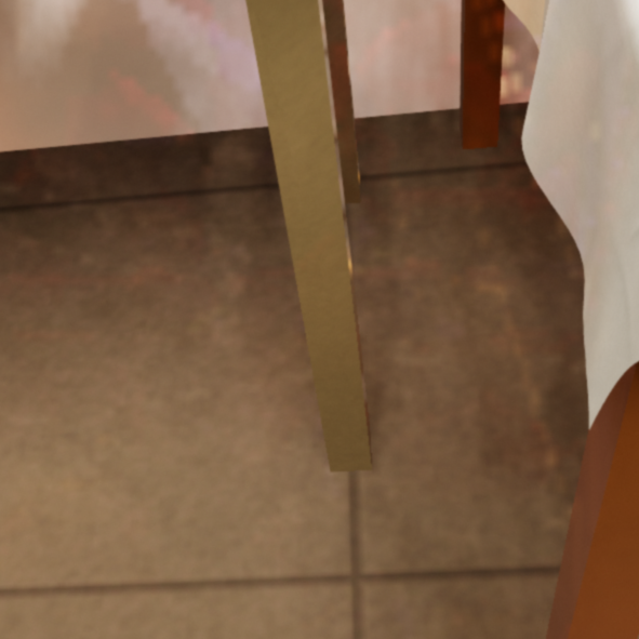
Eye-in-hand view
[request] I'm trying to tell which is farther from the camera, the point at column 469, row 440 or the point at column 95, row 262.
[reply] the point at column 95, row 262
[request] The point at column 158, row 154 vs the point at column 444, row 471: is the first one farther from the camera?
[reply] yes
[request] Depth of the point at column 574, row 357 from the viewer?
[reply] 108.5 cm
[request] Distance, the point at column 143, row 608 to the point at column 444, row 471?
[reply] 30.9 cm
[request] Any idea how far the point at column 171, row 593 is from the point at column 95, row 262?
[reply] 42.7 cm
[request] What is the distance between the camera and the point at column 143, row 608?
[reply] 96.2 cm
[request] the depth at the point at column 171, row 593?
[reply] 96.8 cm
